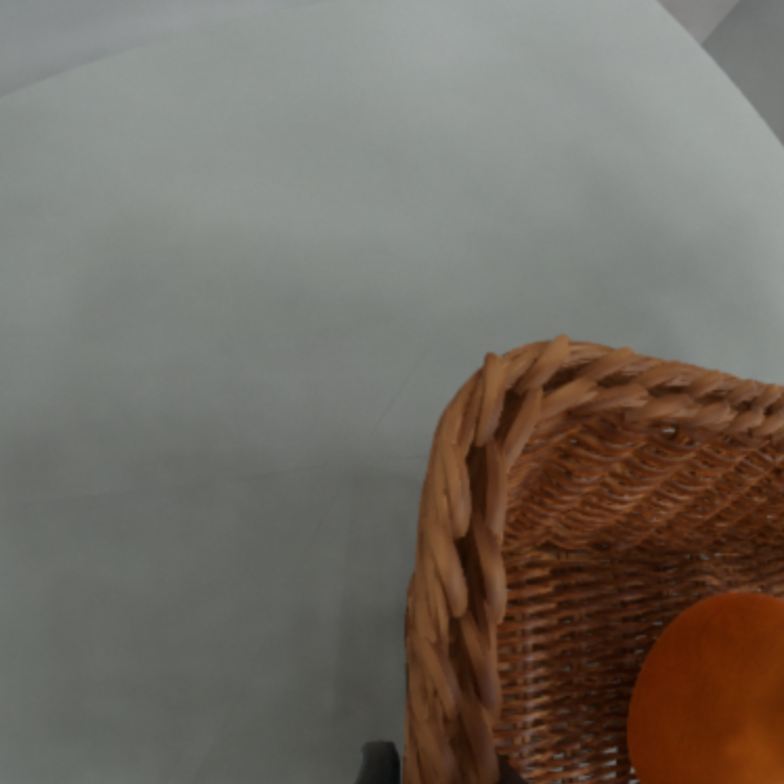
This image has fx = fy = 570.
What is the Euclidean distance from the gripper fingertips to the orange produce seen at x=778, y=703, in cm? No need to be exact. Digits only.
11
